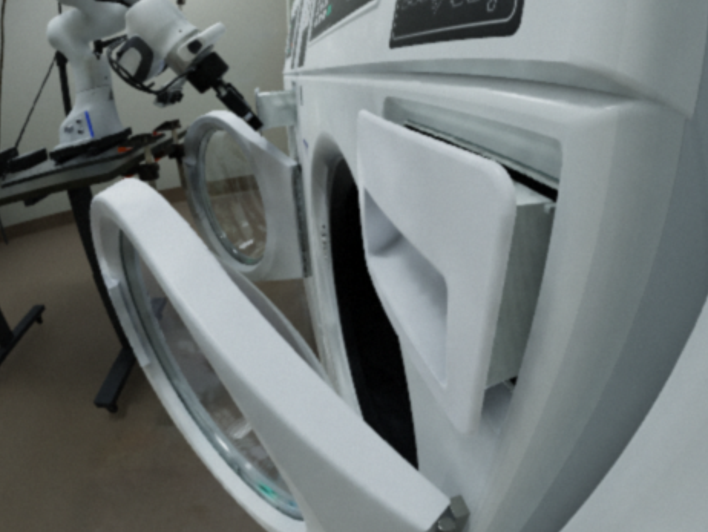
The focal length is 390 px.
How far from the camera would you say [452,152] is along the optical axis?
0.310 ft

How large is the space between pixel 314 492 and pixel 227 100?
62.5 cm

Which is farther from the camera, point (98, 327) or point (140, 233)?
point (98, 327)

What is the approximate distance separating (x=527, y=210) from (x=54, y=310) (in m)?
2.19

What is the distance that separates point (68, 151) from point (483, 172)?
3.727ft

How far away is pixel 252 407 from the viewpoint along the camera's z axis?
197 millimetres

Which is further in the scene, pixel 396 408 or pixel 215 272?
pixel 396 408

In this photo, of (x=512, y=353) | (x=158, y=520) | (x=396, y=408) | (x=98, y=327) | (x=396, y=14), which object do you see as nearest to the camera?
(x=512, y=353)

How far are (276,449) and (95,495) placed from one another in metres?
1.03

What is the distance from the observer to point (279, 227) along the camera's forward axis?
2.763ft

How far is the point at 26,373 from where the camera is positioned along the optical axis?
46.23 inches

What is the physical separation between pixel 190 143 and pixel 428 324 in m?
1.08

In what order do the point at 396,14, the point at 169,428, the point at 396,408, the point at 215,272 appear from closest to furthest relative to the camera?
the point at 396,14 → the point at 215,272 → the point at 396,408 → the point at 169,428

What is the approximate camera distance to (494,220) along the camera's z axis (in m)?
0.08

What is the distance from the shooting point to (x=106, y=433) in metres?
0.97

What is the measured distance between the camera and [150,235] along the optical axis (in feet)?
0.79

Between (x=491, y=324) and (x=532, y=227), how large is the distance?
0.095 feet

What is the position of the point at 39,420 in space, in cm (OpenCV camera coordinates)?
(-111.4, 54.0, 97.5)

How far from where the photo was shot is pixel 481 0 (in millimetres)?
92

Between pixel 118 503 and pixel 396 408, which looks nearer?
pixel 396 408

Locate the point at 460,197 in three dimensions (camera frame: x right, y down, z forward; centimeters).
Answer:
(2.7, -1.7, 9.4)

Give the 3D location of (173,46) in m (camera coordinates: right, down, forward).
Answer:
(-0.322, -0.386, 0.561)

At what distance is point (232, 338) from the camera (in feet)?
0.67
